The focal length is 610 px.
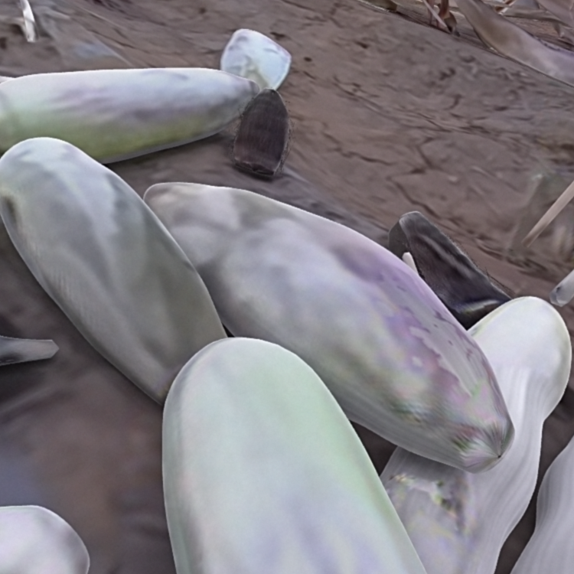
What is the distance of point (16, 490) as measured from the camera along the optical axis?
0.593ft

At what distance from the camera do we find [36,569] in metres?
0.111

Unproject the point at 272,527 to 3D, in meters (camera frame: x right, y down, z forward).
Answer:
(-0.003, 0.049, 0.118)

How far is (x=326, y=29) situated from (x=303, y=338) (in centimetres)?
76.2

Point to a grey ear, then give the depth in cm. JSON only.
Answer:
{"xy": [135, 286], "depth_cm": 22.4}

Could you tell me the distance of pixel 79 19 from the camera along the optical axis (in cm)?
65.8

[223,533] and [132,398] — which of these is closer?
[223,533]

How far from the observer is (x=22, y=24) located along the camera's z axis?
599 millimetres

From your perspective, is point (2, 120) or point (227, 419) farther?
point (2, 120)

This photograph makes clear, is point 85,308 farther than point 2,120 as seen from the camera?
No

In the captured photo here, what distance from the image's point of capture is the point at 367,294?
0.196 m

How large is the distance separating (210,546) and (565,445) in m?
0.198

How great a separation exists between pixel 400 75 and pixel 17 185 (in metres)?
0.634

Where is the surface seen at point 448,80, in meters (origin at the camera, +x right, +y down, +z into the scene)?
(0.201, -0.253, 0.792)

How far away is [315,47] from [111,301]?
0.665 metres

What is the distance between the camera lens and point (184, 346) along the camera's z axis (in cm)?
21.5

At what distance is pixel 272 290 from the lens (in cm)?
21.8

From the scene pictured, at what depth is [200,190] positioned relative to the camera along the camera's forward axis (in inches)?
11.88
